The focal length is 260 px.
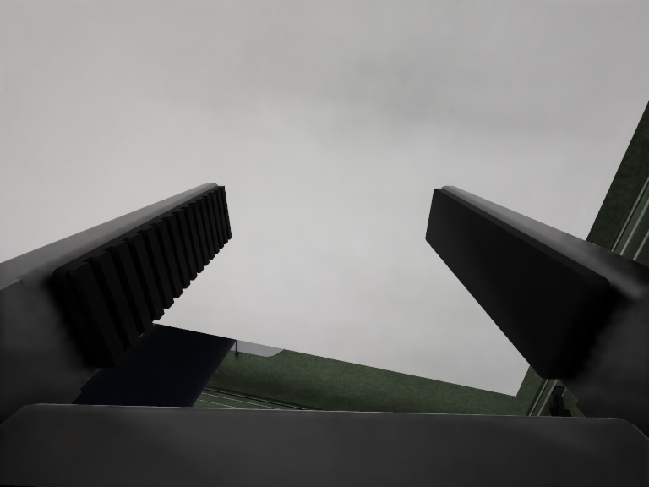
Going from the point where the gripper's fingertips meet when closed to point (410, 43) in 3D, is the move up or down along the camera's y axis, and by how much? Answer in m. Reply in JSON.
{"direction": "up", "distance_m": 0.104}

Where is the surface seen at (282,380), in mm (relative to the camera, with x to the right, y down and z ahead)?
(-166, 546, 1054)

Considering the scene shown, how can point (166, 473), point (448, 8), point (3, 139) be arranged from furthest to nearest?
point (3, 139) > point (448, 8) > point (166, 473)

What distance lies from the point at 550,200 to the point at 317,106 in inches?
6.60

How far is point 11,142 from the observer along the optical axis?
205 millimetres

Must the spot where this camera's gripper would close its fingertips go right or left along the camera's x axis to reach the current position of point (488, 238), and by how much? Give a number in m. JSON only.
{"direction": "right", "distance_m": 0.037}

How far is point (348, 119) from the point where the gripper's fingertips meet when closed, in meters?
0.093

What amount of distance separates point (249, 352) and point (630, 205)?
1265 mm

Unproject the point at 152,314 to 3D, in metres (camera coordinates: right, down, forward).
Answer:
(-0.038, 0.016, 0.059)

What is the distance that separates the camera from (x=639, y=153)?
0.708 metres

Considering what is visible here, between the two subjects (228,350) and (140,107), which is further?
(228,350)

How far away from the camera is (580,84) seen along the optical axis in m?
0.157

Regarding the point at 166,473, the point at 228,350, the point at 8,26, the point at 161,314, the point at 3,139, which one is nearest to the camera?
the point at 166,473

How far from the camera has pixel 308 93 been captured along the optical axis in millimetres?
173

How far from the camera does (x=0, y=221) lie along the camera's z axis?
0.226m

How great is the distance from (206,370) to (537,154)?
2.071 feet

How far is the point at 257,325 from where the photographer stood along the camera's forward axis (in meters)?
0.229

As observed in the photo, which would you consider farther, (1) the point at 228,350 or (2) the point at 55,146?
(1) the point at 228,350

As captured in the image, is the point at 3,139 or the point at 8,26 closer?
the point at 8,26

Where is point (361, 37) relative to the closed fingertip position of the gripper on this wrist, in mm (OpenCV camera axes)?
(21, -109, 50)

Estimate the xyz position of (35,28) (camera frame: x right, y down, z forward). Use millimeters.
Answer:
(-196, -146, 179)

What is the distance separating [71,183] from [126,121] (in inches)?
2.84

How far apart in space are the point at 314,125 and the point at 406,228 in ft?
0.317

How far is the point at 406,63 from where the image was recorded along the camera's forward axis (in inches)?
6.42

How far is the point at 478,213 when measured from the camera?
67mm

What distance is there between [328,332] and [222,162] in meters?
0.158

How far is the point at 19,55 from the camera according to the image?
0.609ft
